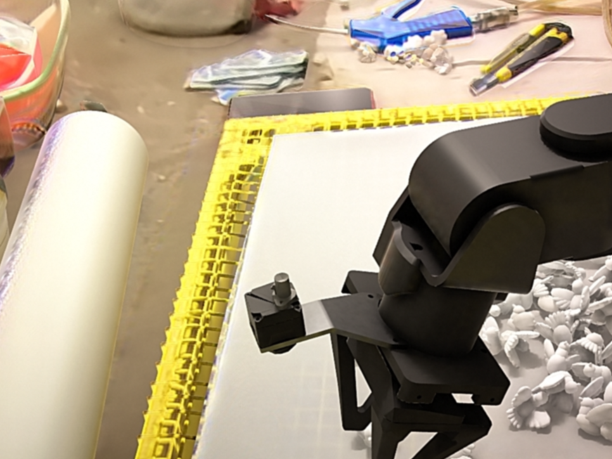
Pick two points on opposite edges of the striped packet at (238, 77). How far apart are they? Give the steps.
Actual span ≈ 13.8 cm
Edges: (191, 88), (307, 63)
Span in pixels = √((307 - 191)² + (88 - 63)²) = 119 px
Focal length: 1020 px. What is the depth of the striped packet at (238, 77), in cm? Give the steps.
Depth = focal length × actual span / span in pixels = 1020 × 13.8 / 119 = 118.3 cm
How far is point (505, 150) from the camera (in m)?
0.524
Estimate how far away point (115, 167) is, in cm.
88.9
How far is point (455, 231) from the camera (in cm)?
50.4
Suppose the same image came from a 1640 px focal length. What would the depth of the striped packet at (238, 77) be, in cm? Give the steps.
Depth = focal length × actual span / span in pixels = 1640 × 13.8 / 119 = 190.2 cm
